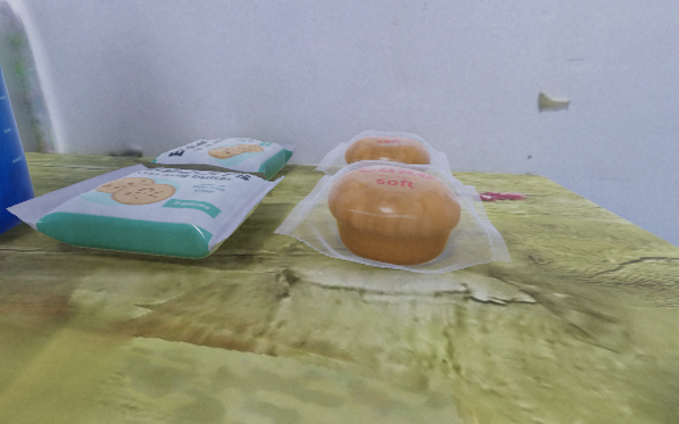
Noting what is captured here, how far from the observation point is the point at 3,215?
177 mm

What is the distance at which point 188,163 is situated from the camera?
25.6 centimetres

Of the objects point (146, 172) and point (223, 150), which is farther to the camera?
point (223, 150)

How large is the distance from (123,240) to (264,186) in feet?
0.27

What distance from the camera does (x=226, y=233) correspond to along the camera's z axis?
0.508 ft

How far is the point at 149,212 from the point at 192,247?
0.03 m

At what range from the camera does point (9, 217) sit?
0.18 metres

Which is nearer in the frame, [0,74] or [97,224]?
[97,224]

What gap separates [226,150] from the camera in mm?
265

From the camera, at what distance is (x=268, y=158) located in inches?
10.77

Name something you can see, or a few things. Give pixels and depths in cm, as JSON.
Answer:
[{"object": "white green biscuit pack", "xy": [116, 221], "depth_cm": 15.8}, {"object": "wrapped orange cake", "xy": [459, 235], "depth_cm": 14.0}]

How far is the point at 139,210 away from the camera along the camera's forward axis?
0.16m

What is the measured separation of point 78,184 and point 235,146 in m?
0.12

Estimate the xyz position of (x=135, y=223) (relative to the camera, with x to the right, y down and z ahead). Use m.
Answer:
(-0.088, 0.005, 0.157)

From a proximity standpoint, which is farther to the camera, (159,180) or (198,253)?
(159,180)

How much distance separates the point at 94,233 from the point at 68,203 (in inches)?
0.77

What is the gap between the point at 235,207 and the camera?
17.9 cm

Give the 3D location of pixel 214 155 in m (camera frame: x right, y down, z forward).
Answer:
(-0.089, -0.040, 0.257)
